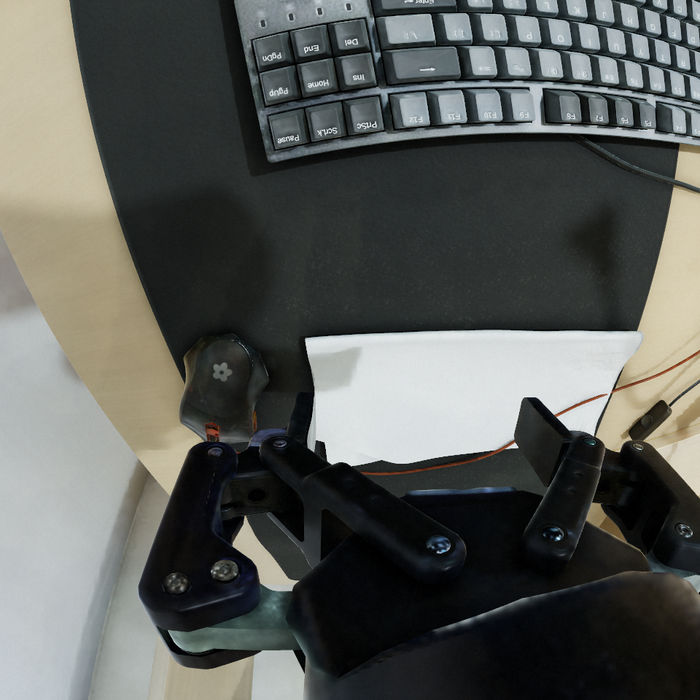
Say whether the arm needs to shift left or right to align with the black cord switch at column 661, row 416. Right
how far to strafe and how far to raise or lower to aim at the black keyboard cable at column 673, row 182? Right by 21.0 centimetres and up by 13.0 centimetres
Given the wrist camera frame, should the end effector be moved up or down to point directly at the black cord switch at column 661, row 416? Down
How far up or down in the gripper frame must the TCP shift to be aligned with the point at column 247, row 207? Up by 8.8 centimetres
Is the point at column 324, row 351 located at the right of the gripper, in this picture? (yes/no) No
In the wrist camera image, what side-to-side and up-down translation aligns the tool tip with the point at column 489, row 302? Right by 7.2 centimetres and up by 2.4 centimetres
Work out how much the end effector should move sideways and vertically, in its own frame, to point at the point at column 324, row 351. Left by 4.7 centimetres and down by 1.4 centimetres
